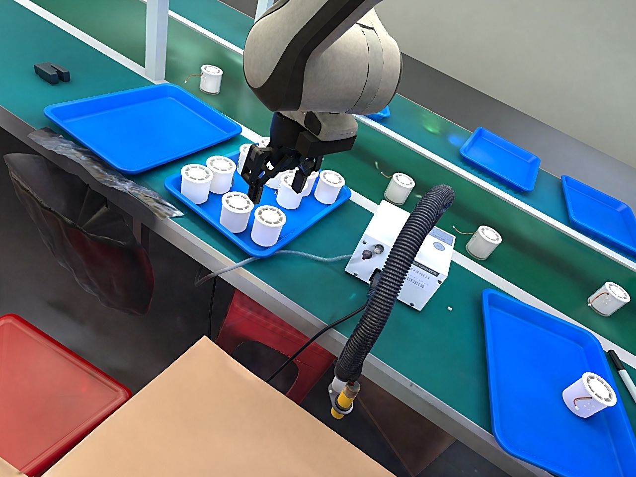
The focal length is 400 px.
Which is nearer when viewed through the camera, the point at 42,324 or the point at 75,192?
the point at 75,192

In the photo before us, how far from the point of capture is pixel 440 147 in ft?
4.319

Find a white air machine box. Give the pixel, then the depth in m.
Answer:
(413, 276), 0.689 m

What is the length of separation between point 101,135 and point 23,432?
1.830 feet

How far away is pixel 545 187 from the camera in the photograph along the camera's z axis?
134.9 centimetres

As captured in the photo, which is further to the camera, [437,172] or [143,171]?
[437,172]

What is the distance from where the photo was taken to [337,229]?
83.2 centimetres

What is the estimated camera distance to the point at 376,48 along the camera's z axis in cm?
42.2

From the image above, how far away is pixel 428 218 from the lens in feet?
1.491

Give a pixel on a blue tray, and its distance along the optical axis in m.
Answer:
[153,133], 0.872 m

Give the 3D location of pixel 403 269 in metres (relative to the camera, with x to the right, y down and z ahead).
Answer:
(0.093, 0.034, 0.435)

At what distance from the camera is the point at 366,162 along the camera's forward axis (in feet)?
3.615

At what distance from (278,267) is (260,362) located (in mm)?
778

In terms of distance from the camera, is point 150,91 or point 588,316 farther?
point 150,91

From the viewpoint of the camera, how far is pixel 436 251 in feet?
2.311

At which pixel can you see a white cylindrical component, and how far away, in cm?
[267,234], 70.3 cm

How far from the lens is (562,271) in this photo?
39.39 inches

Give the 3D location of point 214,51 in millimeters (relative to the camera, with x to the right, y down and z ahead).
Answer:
(-348, -629, 1338)

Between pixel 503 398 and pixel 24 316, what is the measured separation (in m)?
1.352

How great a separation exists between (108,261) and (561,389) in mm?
833
